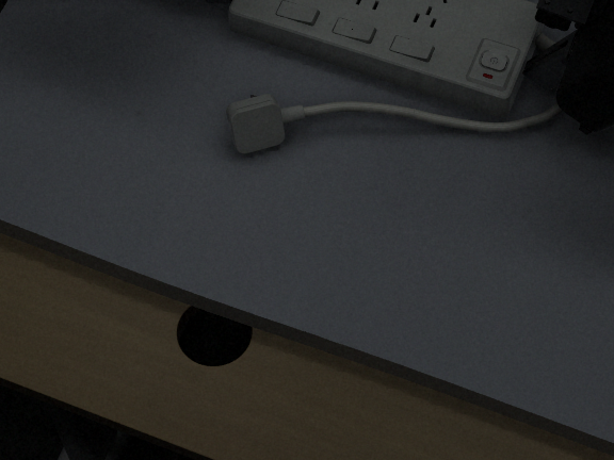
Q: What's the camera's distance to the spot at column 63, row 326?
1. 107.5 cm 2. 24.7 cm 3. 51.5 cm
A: 1
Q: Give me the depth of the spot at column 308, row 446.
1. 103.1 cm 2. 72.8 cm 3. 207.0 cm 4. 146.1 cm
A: 1
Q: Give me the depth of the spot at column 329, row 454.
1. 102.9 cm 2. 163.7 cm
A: 1
